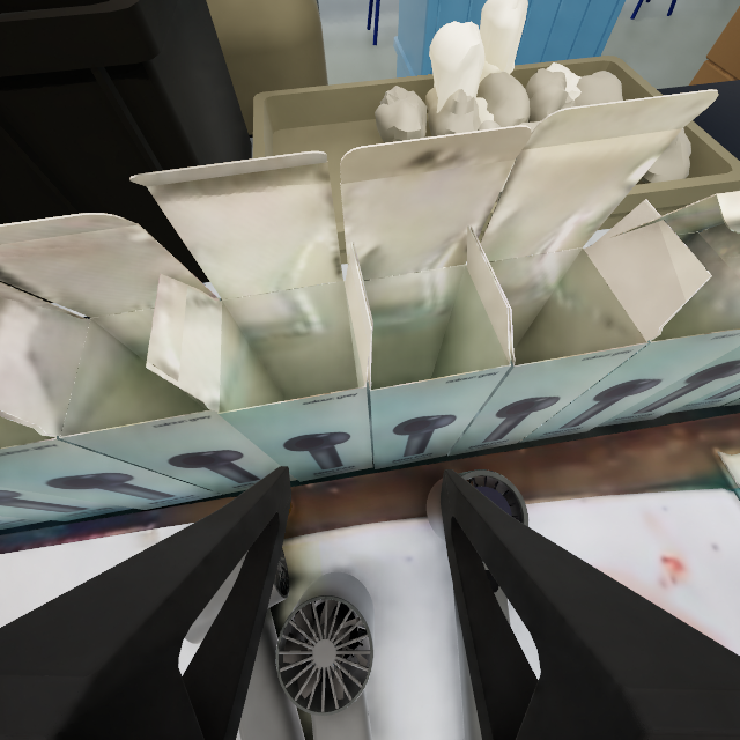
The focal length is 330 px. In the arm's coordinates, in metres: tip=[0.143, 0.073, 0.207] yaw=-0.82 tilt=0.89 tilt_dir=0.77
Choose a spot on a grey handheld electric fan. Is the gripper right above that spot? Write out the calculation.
Grey handheld electric fan: pixel (317, 648)
Where the gripper would land: (374, 521)
Offset right in the picture ≈ -0.031 m
Offset up in the picture ≈ -0.070 m
Picture right, in the arm's axes = (cos(yaw), sin(yaw)) = (cos(-0.82), sin(-0.82)) = (0.682, -0.731)
Picture up, in the arm's axes = (-sin(yaw), cos(yaw)) = (0.731, 0.682)
Move = offset right × picture right + offset up × picture up = -0.031 × (0.682, -0.731) + (-0.070) × (0.731, 0.682) = (-0.072, -0.025) m
Goal = tip + move = (0.143, 0.073) + (-0.072, -0.025) = (0.071, 0.048) m
Distance to move = √((-0.072)² + (-0.025)²) = 0.076 m
Lined up (within 0.02 m)? 0.076 ≥ 0.02, so no
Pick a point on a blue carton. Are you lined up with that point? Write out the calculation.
Blue carton: pixel (616, 305)
Where the gripper would land: (374, 521)
Offset right in the picture ≈ 0.129 m
Offset up in the picture ≈ 0.096 m
Picture right, in the arm's axes = (cos(yaw), sin(yaw)) = (cos(-0.82), sin(-0.82)) = (0.682, -0.731)
Picture up, in the arm's axes = (-sin(yaw), cos(yaw)) = (0.731, 0.682)
Move = offset right × picture right + offset up × picture up = 0.129 × (0.682, -0.731) + 0.096 × (0.731, 0.682) = (0.158, -0.029) m
Goal = tip + move = (0.143, 0.073) + (0.158, -0.029) = (0.301, 0.044) m
Distance to move = √(0.158² + (-0.029)²) = 0.161 m
Lined up (within 0.02 m)? 0.161 ≥ 0.02, so no
